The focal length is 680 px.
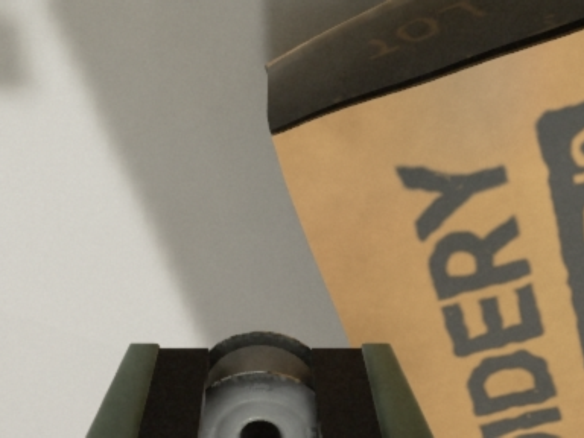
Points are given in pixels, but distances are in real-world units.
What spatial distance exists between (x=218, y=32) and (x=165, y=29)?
16 mm

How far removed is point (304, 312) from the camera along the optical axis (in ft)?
0.807

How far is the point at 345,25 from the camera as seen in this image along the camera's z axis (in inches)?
6.12

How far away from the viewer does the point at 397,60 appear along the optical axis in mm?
121

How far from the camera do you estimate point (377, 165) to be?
0.386 feet

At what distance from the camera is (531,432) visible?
142 millimetres

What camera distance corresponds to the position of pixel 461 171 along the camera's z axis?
11.8 centimetres

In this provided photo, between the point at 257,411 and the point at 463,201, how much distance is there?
52 millimetres

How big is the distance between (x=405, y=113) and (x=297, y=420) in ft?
0.172

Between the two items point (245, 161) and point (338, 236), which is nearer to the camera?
point (338, 236)

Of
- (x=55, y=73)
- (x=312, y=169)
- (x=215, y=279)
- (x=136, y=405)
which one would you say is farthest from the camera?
(x=215, y=279)

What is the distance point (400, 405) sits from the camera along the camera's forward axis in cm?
8.9

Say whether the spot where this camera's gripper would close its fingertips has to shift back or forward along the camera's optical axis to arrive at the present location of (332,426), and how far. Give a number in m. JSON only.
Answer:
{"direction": "back", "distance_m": 0.018}

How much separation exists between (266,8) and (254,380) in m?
0.138

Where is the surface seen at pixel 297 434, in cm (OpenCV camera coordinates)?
(0.1, 3.1, 9.8)

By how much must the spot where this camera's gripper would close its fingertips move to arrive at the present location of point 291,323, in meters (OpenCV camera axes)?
(0.005, 0.008, 0.143)

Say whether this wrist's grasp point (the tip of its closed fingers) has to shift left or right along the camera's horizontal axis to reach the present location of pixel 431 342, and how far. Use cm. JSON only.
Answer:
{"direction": "right", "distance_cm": 3.2}

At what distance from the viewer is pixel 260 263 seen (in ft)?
0.778

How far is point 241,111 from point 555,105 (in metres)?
0.119

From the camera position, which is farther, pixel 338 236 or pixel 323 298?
pixel 323 298

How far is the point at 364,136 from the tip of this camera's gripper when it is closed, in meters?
0.049

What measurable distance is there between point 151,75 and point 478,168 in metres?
0.124

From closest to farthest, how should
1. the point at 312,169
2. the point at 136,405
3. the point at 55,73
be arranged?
1. the point at 136,405
2. the point at 312,169
3. the point at 55,73

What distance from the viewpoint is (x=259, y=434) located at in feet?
0.337

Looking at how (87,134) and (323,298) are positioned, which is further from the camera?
(323,298)

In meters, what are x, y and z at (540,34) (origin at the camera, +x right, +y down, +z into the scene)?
(0.040, -0.030, 0.111)

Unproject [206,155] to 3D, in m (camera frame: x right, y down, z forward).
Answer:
(-0.028, -0.021, 0.220)
